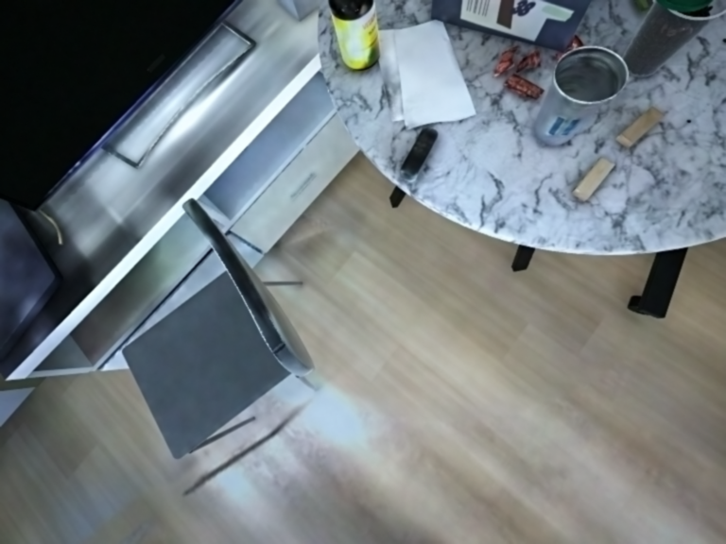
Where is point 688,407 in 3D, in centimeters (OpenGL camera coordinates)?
(109.5, -45.6, -109.1)

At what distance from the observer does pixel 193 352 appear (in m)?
0.862

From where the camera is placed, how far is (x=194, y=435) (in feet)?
2.671

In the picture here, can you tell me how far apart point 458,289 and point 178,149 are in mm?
1035

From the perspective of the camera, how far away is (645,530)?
3.400 feet

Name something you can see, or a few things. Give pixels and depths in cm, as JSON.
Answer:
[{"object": "vitamin bottle", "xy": [348, 23], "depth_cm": 55.6}, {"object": "grey chair", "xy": [184, 370], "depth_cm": 85.5}, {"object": "wooden block", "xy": [644, 125], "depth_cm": 54.5}, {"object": "silver container", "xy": [587, 80], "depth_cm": 51.1}, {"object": "white paper sheet", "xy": [426, 92], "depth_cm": 62.5}]

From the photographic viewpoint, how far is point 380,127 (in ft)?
2.059

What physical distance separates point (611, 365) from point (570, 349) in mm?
137

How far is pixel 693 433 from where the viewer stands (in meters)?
1.074

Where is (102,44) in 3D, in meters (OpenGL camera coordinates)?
(-0.575, 0.502, -0.716)

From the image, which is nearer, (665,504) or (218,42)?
(218,42)

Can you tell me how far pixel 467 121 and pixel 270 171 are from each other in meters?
0.651

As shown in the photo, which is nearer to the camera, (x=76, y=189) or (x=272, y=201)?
(x=76, y=189)

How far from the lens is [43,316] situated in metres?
0.793

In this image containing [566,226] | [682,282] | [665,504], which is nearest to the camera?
[566,226]

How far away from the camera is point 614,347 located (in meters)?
1.159

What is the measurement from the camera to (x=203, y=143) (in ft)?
2.757

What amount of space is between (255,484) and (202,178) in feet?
3.641
